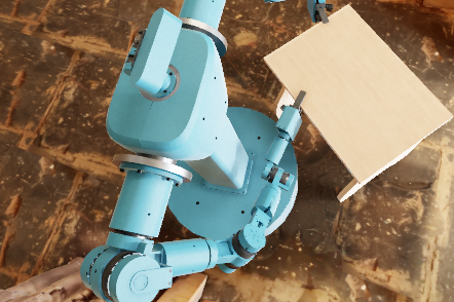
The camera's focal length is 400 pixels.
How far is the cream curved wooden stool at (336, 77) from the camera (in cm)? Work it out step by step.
Actual span ≈ 57.8 cm
Opposite edges: (303, 32), (398, 161)
Span in the image = √((398 - 303)² + (161 - 32)²) = 160 px
Depth = focal length × actual span / span in the image = 400 × 57.8 / 160 = 144.5 cm
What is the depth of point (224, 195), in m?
1.60
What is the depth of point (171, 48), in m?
0.71
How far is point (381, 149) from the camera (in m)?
1.32
